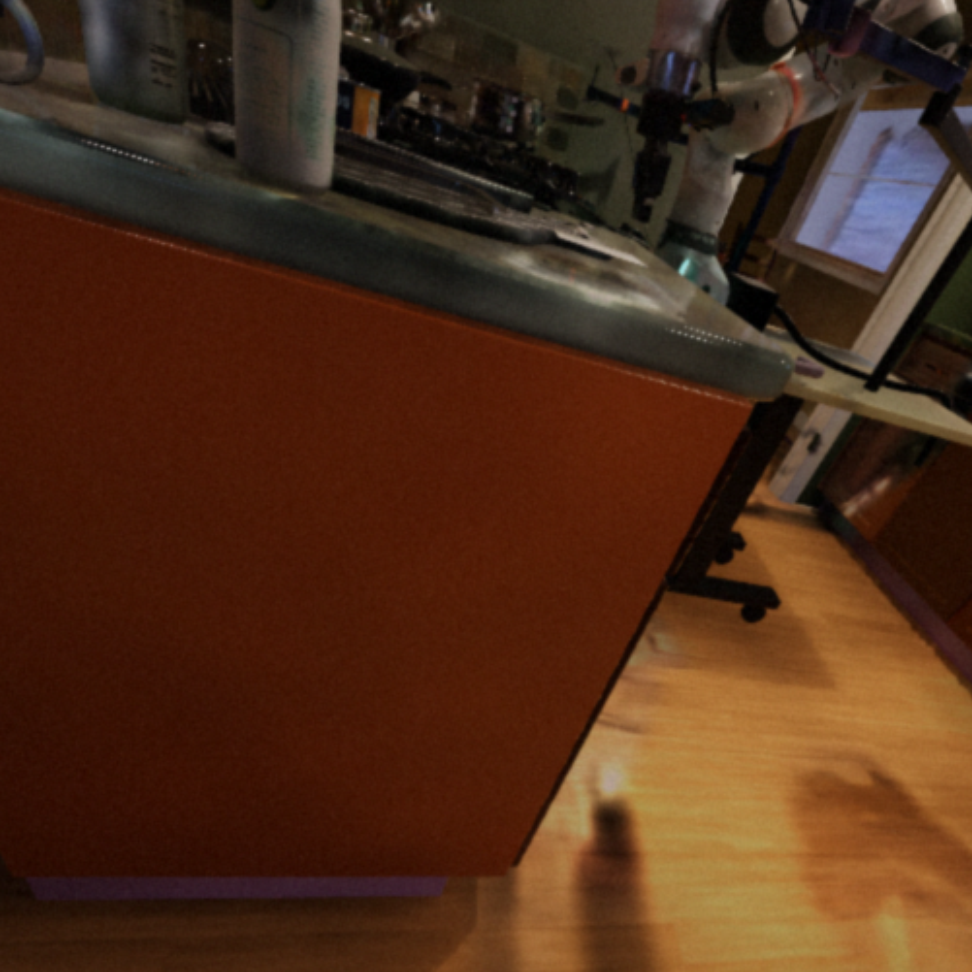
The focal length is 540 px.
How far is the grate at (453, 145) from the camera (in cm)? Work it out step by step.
Real size ≈ 30.4 cm
Edges: (386, 120), (577, 193)
Apparent size = √((577 − 386)² + (193 − 120)²) = 204 px
Distance from the camera = focal length × real size / apparent size = 540 × 30.4 / 204 = 80.5 cm
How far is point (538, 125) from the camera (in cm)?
119.9
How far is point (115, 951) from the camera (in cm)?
69.8
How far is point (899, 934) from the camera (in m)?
1.039
